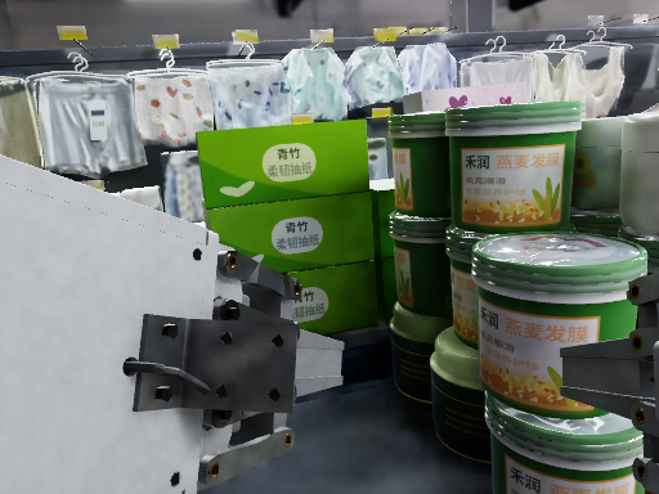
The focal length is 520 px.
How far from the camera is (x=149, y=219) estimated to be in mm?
155

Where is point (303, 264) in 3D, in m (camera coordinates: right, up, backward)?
(-0.030, -0.020, -0.605)

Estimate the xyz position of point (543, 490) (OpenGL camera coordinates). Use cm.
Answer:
(12.5, -14.3, -30.6)

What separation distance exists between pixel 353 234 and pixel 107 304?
0.48 m

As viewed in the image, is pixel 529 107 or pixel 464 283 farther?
pixel 464 283

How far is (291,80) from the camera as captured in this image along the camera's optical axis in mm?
1842

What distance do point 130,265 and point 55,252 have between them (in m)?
0.02

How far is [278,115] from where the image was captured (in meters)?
1.91

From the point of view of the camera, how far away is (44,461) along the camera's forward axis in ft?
0.40

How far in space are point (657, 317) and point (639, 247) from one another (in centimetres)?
13.1

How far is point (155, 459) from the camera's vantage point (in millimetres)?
152

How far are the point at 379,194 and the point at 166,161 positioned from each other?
1.33m

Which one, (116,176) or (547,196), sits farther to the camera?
(116,176)

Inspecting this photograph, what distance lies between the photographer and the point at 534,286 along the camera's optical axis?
0.28m

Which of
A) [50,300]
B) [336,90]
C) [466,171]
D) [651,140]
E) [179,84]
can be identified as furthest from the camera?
[336,90]

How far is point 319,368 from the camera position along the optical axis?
266 millimetres

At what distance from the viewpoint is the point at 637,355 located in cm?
19.5
